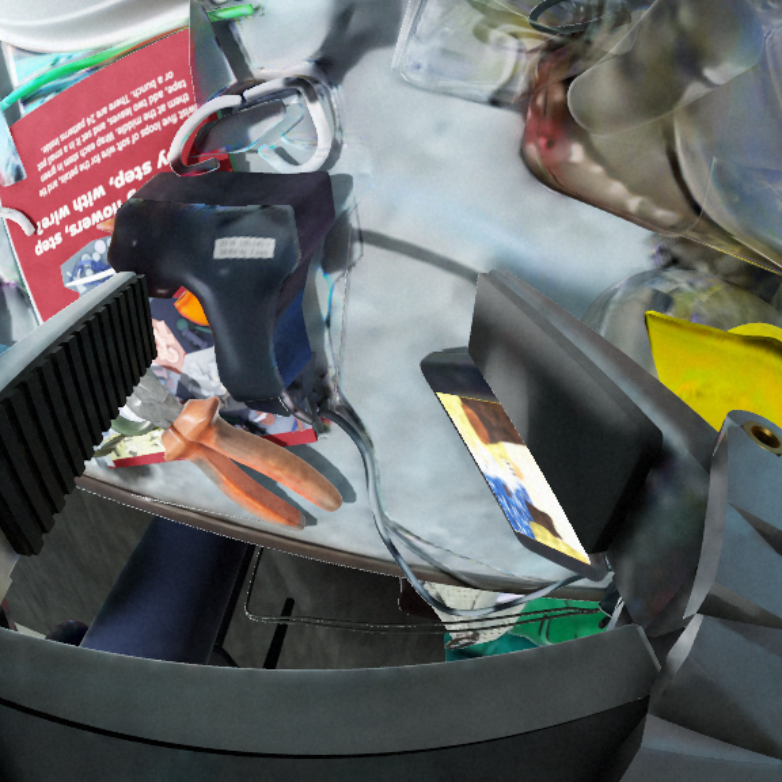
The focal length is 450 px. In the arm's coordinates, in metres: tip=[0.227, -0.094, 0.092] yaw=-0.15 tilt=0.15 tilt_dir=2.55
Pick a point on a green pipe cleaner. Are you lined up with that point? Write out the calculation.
Green pipe cleaner: pixel (183, 23)
Spot straight below the gripper: (348, 236)
Gap right in the image ≈ -0.085 m
Gap up in the image ≈ 0.119 m
Image right, in the arm's axes = (cos(yaw), sin(yaw)) = (cos(-0.15), sin(-0.15)) = (0.989, -0.149)
Image up, in the arm's axes = (-sin(yaw), cos(yaw)) = (0.149, 0.989)
Move = gap right × image right + gap up × image up = -0.085 × (0.989, -0.149) + 0.119 × (0.149, 0.989) = (-0.066, 0.130) m
Target = tip + move = (0.227, -0.094) + (-0.066, 0.130) = (0.161, 0.036) m
Length of the move = √((-0.066)² + 0.130²) = 0.146 m
Lined up (within 0.02 m)? 0.146 ≥ 0.02, so no
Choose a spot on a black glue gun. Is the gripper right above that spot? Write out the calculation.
Black glue gun: pixel (183, 242)
Spot straight below the gripper: (348, 236)
Gap right in the image ≈ -0.073 m
Gap up in the image ≈ 0.002 m
Image right, in the arm's axes = (cos(yaw), sin(yaw)) = (cos(-0.15), sin(-0.15)) = (0.989, -0.149)
Image up, in the arm's axes = (-sin(yaw), cos(yaw)) = (0.149, 0.989)
Move = gap right × image right + gap up × image up = -0.073 × (0.989, -0.149) + 0.002 × (0.149, 0.989) = (-0.072, 0.013) m
Target = tip + move = (0.227, -0.094) + (-0.072, 0.013) = (0.155, -0.081) m
Length of the move = √((-0.072)² + 0.013²) = 0.073 m
Lined up (within 0.02 m)? 0.073 ≥ 0.02, so no
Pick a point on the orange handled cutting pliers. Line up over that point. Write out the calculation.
Orange handled cutting pliers: pixel (183, 424)
Spot straight below the gripper: (348, 236)
Gap right in the image ≈ -0.087 m
Gap up in the image ≈ -0.097 m
Image right, in the arm's axes = (cos(yaw), sin(yaw)) = (cos(-0.15), sin(-0.15)) = (0.989, -0.149)
Image up, in the arm's axes = (-sin(yaw), cos(yaw)) = (0.149, 0.989)
Move = gap right × image right + gap up × image up = -0.087 × (0.989, -0.149) + (-0.097) × (0.149, 0.989) = (-0.100, -0.083) m
Target = tip + move = (0.227, -0.094) + (-0.100, -0.083) = (0.127, -0.177) m
Length of the move = √((-0.100)² + (-0.083)²) = 0.130 m
Lined up before the move (within 0.02 m)? 0.130 ≥ 0.02, so no
